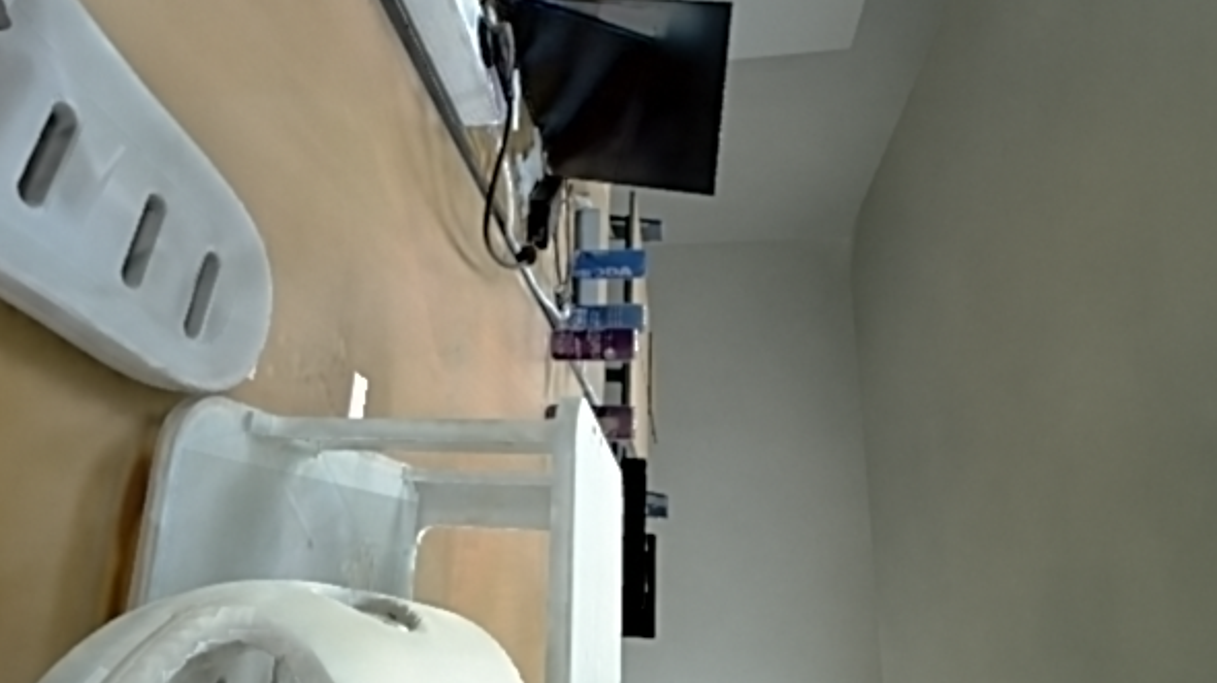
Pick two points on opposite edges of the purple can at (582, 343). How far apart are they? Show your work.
Actual span ~ 13.3 cm
Edge pixels: (549, 343), (636, 343)
Span in the image = 636 - 549 = 87 px
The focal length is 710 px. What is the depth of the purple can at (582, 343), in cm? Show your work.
Distance = focal length * actual span / span in the image = 710 * 13.3 / 87 = 108.5 cm
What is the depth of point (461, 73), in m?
0.55
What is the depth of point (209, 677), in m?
0.12
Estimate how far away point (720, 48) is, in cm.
72.5
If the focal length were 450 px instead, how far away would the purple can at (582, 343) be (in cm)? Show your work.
Distance = focal length * actual span / span in the image = 450 * 13.3 / 87 = 68.8 cm
